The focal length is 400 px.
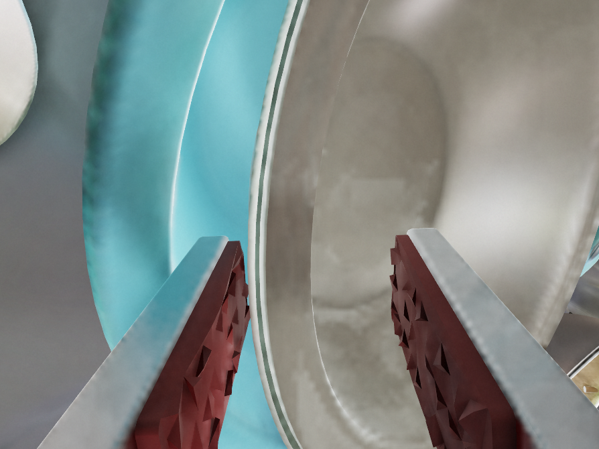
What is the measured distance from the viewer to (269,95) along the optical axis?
0.05 m

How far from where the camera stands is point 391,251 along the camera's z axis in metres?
0.07

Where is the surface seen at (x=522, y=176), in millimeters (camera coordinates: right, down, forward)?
(103, -22, 180)

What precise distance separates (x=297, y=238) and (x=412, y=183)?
115 mm

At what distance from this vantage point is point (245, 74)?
15.5 cm

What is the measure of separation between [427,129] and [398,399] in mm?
107

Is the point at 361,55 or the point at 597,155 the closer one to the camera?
the point at 361,55

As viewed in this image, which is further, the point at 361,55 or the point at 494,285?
the point at 494,285

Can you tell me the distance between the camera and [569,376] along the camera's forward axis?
28.4 centimetres

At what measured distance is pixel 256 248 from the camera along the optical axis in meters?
0.06

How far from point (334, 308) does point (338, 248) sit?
0.086 ft

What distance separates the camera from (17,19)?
0.324ft

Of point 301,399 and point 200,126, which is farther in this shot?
point 200,126

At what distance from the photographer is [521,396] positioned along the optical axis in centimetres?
3.2

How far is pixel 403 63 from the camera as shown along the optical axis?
14.5 centimetres

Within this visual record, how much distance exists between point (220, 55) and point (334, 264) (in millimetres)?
88

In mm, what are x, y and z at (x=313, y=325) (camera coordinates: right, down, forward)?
(3, 18, 71)

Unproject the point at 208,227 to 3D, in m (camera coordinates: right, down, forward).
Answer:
(-0.037, 0.001, 0.162)

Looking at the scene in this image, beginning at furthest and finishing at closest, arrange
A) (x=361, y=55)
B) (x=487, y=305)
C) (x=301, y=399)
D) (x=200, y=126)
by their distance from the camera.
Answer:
(x=200, y=126)
(x=361, y=55)
(x=301, y=399)
(x=487, y=305)

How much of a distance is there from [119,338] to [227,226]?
11.4cm

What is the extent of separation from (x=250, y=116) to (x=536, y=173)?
13.1 centimetres

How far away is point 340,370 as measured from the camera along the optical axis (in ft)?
0.44

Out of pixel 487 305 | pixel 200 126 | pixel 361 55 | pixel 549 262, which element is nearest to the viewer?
pixel 487 305
